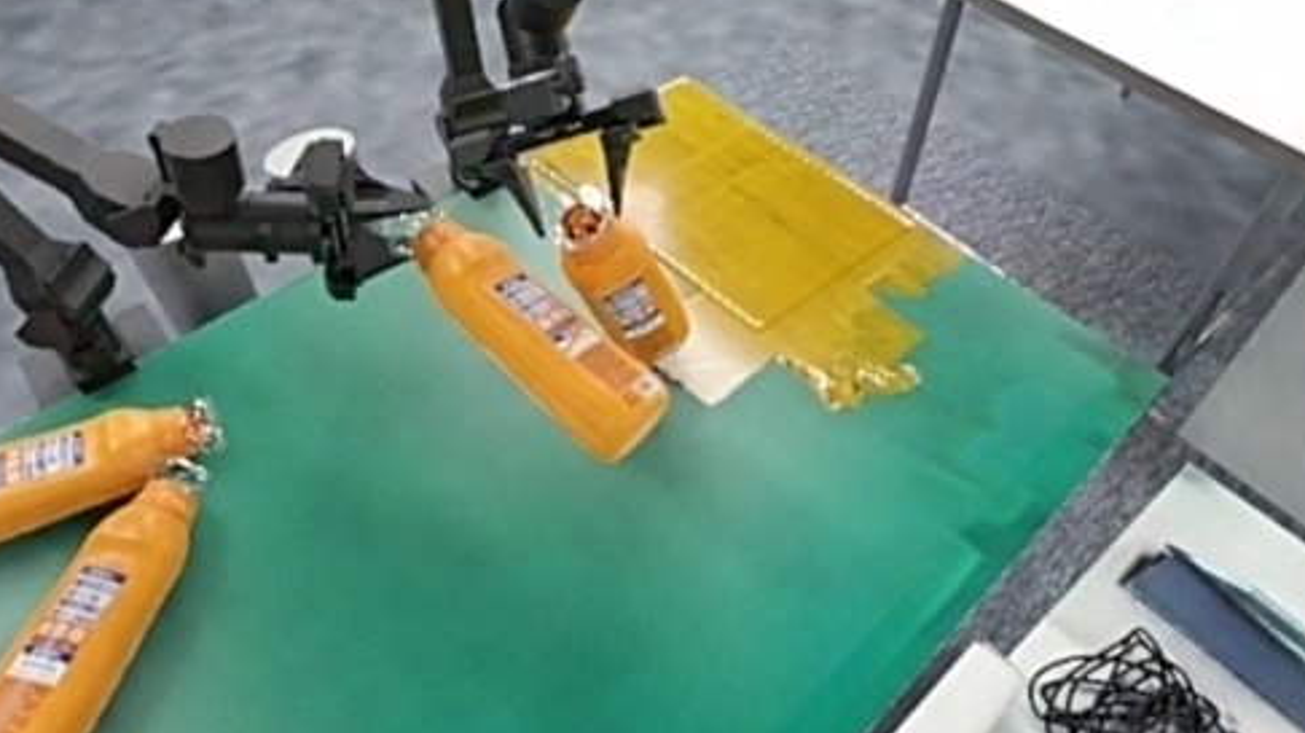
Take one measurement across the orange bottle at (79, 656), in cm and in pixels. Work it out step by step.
Real size ≈ 9.0 cm
Edges: (29, 621), (117, 684)
Size in the image = √((117 − 29)² + (684 − 621)²) = 108 px
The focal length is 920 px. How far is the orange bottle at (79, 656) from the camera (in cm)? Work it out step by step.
Depth = focal length × real size / size in the image = 920 × 9.0 / 108 = 76.7 cm
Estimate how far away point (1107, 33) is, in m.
1.523
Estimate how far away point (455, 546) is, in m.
0.886
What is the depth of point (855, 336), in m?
1.080
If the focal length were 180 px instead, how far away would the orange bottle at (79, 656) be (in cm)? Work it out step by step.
Depth = focal length × real size / size in the image = 180 × 9.0 / 108 = 15.0 cm
